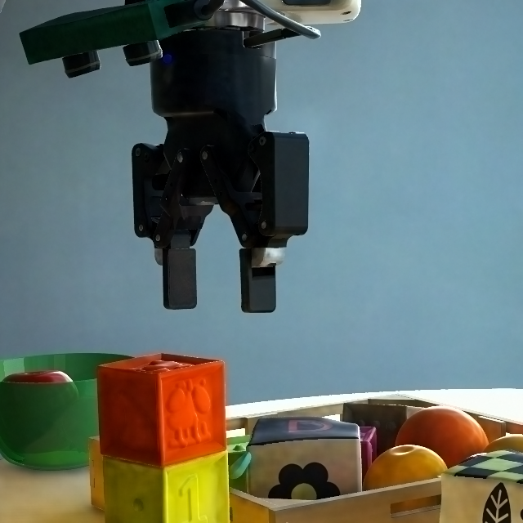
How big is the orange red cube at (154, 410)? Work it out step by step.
Physical size ≈ 7.5 cm
Opposite edges: (98, 412), (225, 408)
Apparent size = √((225 - 98)² + (412 - 408)²) = 127 px
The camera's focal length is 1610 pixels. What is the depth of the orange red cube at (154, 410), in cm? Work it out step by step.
Distance = focal length × physical size / apparent size = 1610 × 7.5 / 127 = 95.1 cm
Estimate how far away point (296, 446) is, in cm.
108.8
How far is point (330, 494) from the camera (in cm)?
109.0
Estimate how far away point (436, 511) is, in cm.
108.8
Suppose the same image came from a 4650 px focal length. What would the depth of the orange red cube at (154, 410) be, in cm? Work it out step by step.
Distance = focal length × physical size / apparent size = 4650 × 7.5 / 127 = 274.6 cm
